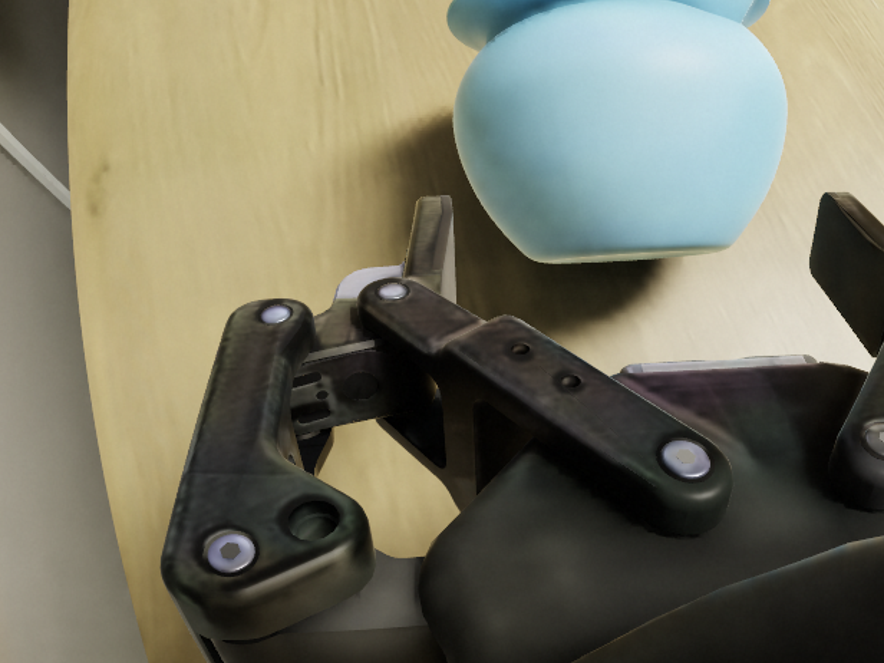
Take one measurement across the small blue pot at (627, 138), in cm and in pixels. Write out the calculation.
Real size ≈ 9.0 cm
Edge pixels: (453, 111), (784, 90)
Apparent size = √((784 − 453)² + (111 − 90)²) = 332 px
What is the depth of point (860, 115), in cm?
27.0
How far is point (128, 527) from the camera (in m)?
0.219
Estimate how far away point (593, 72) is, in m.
0.166
